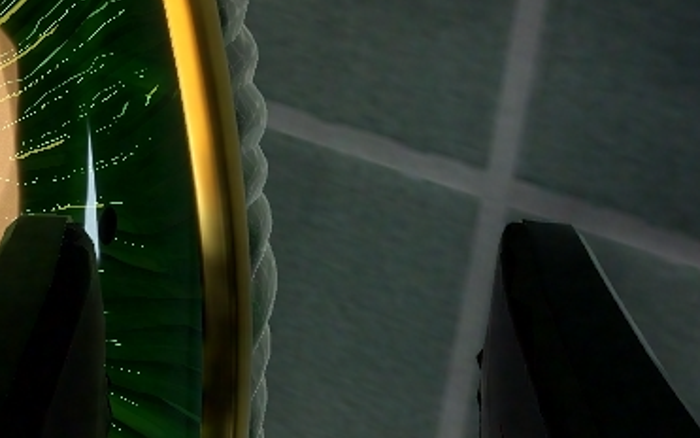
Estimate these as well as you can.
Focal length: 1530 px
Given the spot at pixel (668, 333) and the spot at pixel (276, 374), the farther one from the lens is the spot at pixel (276, 374).
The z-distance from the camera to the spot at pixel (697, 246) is 13.1 centimeters.
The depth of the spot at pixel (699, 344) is 13.3 centimeters.
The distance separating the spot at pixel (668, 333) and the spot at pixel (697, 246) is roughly 0.9 centimeters.
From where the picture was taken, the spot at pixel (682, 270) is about 13.2 centimeters away.
